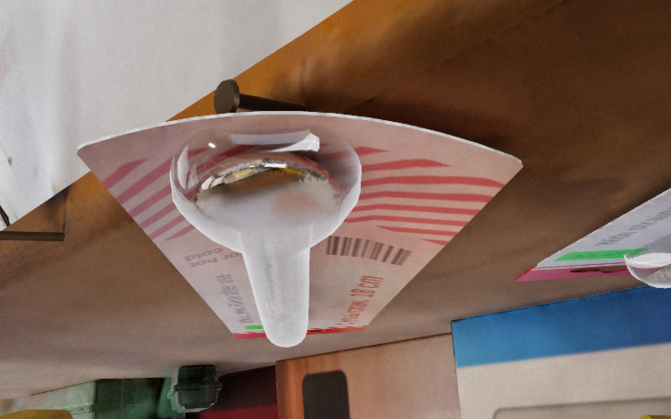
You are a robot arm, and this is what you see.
The range from the camera to the metal straw at (262, 193) is 98 millimetres.
The distance from the camera to the small green block at (204, 381) is 447 millimetres.
Looking through the camera, the surface at (392, 176) is about 111 millimetres away.
Of the surface at (632, 76) and the surface at (526, 336), the camera is closer to the surface at (632, 76).
The range from the camera to the surface at (483, 300) is 263 millimetres.
